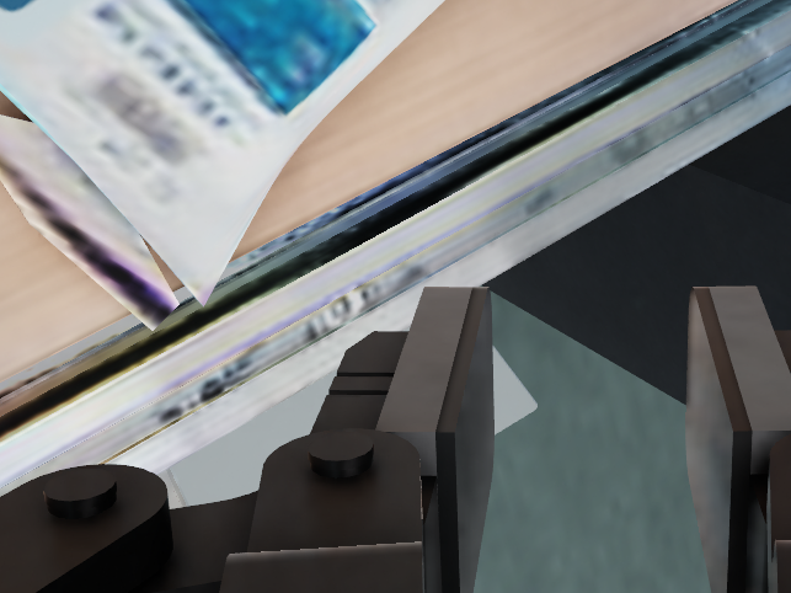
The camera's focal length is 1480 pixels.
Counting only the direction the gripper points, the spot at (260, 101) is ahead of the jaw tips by 127 millimeters.
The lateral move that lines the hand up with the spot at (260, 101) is 60 millimeters to the left.
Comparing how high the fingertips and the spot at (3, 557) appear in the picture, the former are higher.
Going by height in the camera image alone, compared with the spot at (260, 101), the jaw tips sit lower.
